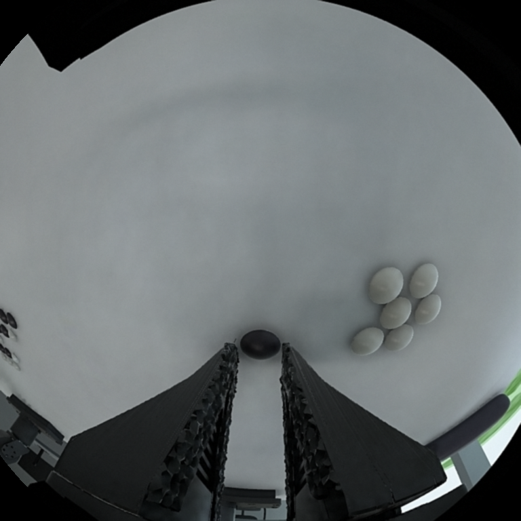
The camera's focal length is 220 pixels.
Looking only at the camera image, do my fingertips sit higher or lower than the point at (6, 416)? higher
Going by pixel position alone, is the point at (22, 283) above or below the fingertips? above
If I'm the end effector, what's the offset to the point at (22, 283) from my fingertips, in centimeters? left 17.3; up 2.3; forward 0.6
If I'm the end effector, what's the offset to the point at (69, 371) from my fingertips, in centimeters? left 16.2; down 6.0; forward 0.7
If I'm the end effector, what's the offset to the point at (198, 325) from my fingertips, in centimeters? left 2.8; up 1.1; forward 0.5
